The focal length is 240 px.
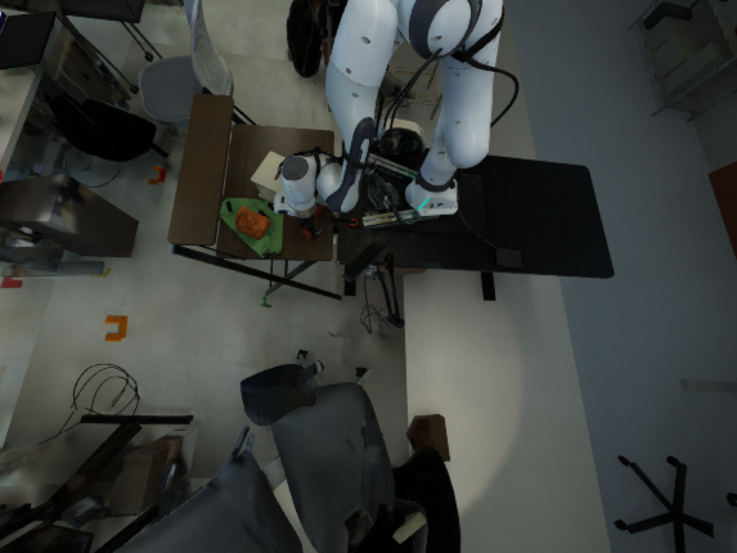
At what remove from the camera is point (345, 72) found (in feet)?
1.54

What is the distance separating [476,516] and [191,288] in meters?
2.24

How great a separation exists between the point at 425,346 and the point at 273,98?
228.2 cm

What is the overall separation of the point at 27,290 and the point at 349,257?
201.0 cm

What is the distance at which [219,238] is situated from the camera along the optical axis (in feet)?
3.02

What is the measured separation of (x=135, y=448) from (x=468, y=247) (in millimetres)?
2017

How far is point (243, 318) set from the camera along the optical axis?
1507 millimetres

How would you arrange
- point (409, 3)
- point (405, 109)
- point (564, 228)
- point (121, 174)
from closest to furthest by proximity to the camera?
point (409, 3), point (564, 228), point (121, 174), point (405, 109)

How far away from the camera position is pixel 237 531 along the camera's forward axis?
626 mm

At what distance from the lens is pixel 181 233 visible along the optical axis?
0.78 m

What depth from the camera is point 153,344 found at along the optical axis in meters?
1.38

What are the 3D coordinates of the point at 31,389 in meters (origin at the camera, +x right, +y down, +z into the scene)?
(-1.871, 0.627, 1.210)

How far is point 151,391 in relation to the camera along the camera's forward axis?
1309 millimetres

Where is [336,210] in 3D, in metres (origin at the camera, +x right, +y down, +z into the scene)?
(-0.093, -0.183, 0.687)

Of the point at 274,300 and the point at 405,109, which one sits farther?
the point at 405,109

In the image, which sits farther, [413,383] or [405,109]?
[405,109]

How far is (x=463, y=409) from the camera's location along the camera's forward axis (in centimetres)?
159.5
